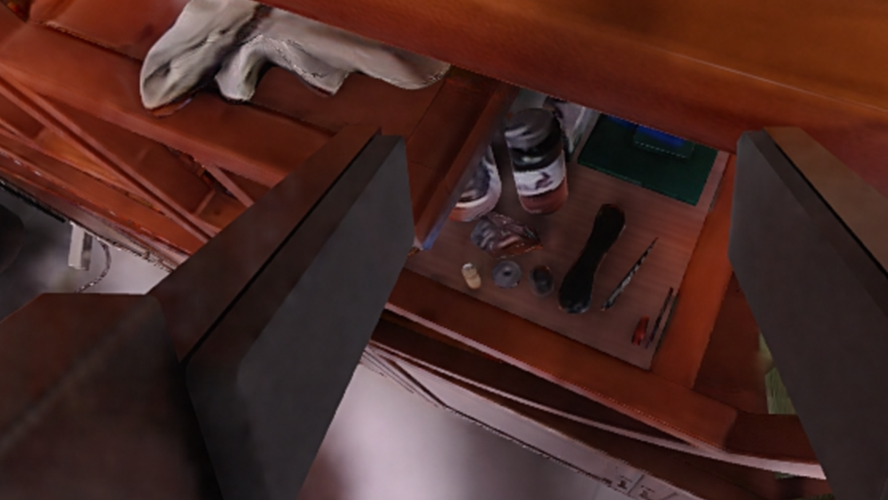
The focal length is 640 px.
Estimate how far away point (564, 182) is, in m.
0.501
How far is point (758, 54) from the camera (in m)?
0.118
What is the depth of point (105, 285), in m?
1.579
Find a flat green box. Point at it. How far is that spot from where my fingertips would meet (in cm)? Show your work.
Where the fingertips would meet: pixel (568, 189), depth ≈ 7.7 cm
Flat green box: pixel (599, 152), depth ≈ 54.2 cm
Ahead = object depth - fingertip depth = 54.2 - 7.7 = 46.5 cm
Right of the fingertips ≈ 4.7 cm
Down from the fingertips ≈ -5.0 cm
Straight-line distance = sqrt(ahead^2 + right^2 + down^2) = sqrt(46.5^2 + 4.7^2 + (-5.0)^2) = 47.0 cm
